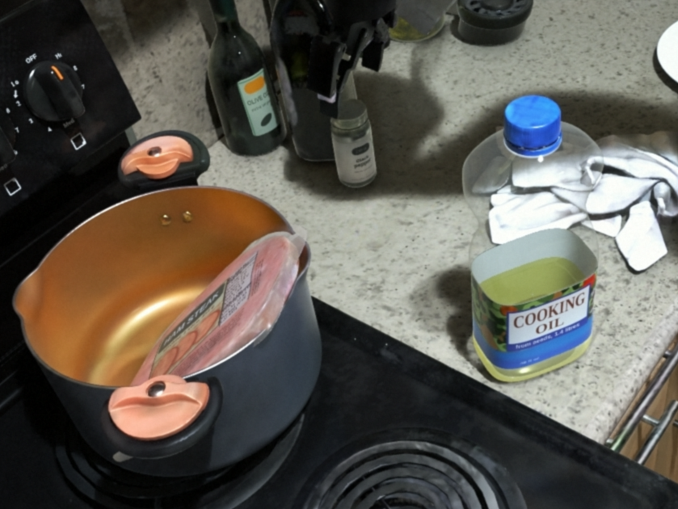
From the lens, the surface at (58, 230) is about 85.1 centimeters away.
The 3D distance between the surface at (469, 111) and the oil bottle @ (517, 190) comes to 49.6 centimeters.
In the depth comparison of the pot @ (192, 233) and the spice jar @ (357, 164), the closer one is the pot.
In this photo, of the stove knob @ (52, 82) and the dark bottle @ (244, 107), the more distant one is the dark bottle.
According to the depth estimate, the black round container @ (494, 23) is 116.5 centimeters from the camera.
